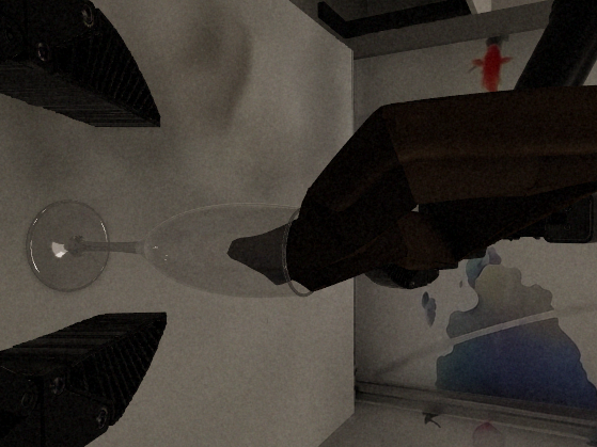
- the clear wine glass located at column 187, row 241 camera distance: 0.301 m
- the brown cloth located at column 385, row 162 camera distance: 0.193 m
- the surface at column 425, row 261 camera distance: 0.345 m
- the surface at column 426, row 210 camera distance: 0.502 m
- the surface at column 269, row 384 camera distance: 0.653 m
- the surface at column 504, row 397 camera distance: 0.883 m
